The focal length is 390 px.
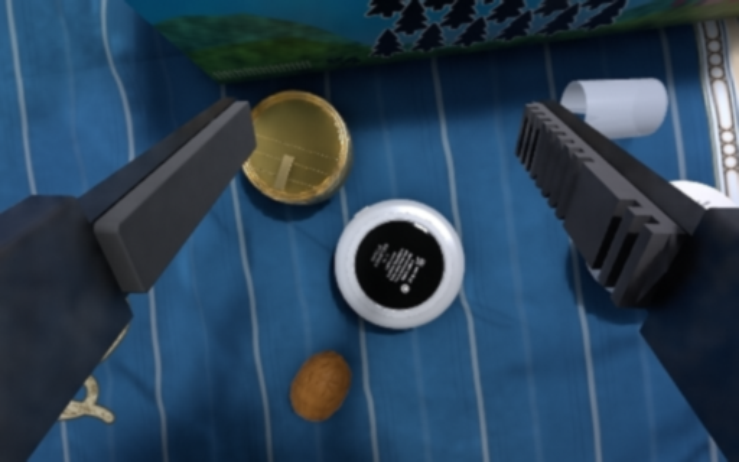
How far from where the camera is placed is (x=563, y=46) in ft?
0.792

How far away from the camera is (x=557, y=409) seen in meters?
0.244

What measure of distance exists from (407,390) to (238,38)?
22.5 cm

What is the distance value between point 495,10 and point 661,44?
0.396 ft

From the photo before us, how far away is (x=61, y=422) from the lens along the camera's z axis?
26.4 centimetres

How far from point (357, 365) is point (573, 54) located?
0.237 metres

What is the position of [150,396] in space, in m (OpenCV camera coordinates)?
(-0.145, 0.110, 0.260)

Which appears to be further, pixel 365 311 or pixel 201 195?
pixel 365 311

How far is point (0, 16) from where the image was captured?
0.263m

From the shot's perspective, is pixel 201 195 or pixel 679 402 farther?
pixel 679 402

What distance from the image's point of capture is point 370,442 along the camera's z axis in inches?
9.90

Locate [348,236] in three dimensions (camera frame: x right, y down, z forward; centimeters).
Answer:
(-1.2, 0.3, 22.4)

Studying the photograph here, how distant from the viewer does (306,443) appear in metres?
0.254

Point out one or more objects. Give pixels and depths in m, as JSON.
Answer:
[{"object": "hollow cylinder", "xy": [625, 100], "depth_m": 0.208}, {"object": "brown walnut", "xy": [328, 389], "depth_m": 0.223}]

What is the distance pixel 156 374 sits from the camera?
260mm

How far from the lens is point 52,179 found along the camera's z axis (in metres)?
0.262

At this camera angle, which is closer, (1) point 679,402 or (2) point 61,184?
(1) point 679,402

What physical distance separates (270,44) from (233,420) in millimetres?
232
